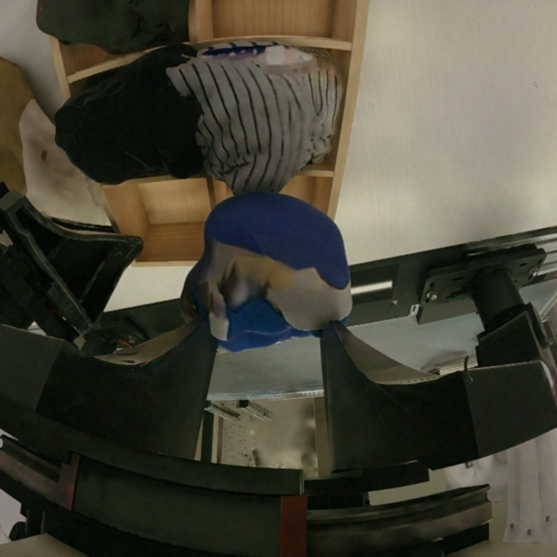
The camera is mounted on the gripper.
From where this photo was taken, how far away is the black rolled underwear located at (108, 115)? 9.8cm
Which has the lower depth value, the point at (132, 265) or the grey striped rolled underwear located at (282, 133)? the grey striped rolled underwear located at (282, 133)
Given the point at (292, 18) and the point at (104, 499), return the one farther from the camera. the point at (292, 18)
Need depth of the point at (83, 206) from the camera. 21.0cm
How distant is the point at (104, 499) from the black rolled underwear located at (108, 115)? 13.9cm
Would the point at (531, 344) be more than 40cm from the camera in this shot? Answer yes or no. no
